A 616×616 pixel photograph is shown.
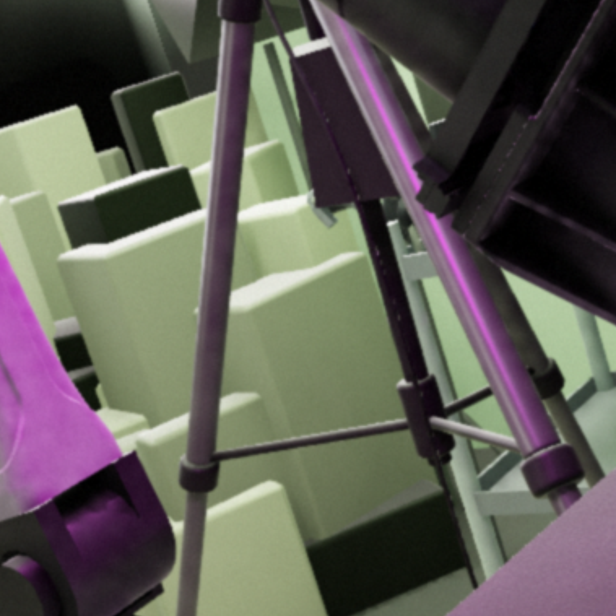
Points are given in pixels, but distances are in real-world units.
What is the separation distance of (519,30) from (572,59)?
0.018 metres

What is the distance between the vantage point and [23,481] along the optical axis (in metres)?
0.635

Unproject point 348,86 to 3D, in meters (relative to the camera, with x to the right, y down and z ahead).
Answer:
(0.031, -0.171, 1.096)

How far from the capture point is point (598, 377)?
7.490 ft

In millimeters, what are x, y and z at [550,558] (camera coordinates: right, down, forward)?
(131, 135, 764)

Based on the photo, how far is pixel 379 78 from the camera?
1.055m

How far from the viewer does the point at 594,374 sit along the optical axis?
228.8 cm

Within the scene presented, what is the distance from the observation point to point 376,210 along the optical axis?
3.908ft

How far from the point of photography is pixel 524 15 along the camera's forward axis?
39.9cm

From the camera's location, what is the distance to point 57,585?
0.637 m

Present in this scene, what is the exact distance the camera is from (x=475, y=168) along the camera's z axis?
44.5cm

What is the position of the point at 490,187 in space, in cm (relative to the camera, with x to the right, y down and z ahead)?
(5.5, -3.6, 42.7)

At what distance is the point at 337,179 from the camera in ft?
3.720

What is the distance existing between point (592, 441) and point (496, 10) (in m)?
1.723
